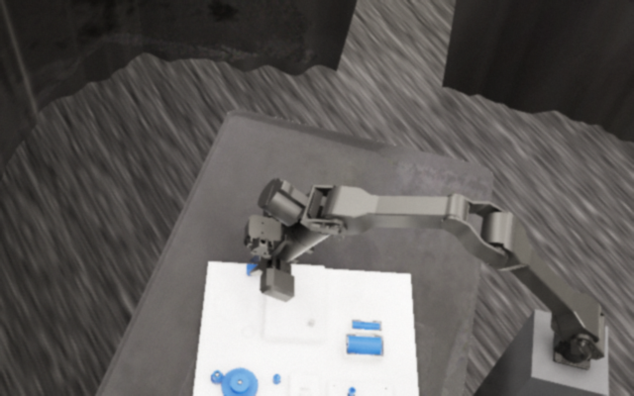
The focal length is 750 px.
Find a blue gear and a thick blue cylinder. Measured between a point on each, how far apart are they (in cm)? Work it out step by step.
Blue gear: at (246, 376), depth ≈ 126.3 cm
Thick blue cylinder: at (367, 347), depth ≈ 130.6 cm
Gap across the image ≈ 21.0 cm
Depth gap = 130.6 − 126.3 = 4.3 cm
Distance = √(gap across the image² + depth gap²) = √(21.0² + 4.3²) = 21.4 cm
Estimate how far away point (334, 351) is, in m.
1.327
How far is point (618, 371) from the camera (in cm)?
219.1
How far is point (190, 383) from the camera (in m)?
1.274
